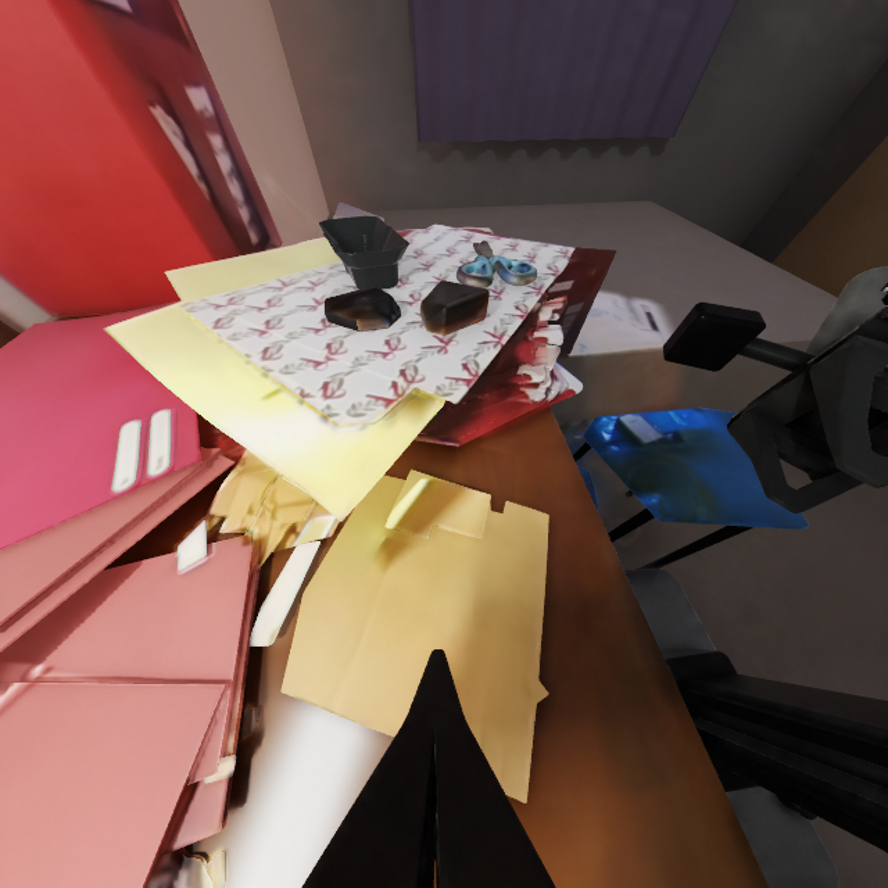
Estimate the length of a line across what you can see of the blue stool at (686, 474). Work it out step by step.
Actual span ≈ 31.6 cm
Edge pixels: (669, 410), (706, 547)
Apparent span = √((706 − 669)² + (547 − 410)²) = 142 px
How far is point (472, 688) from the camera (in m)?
0.123
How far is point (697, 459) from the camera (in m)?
0.501
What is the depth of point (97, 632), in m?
0.129
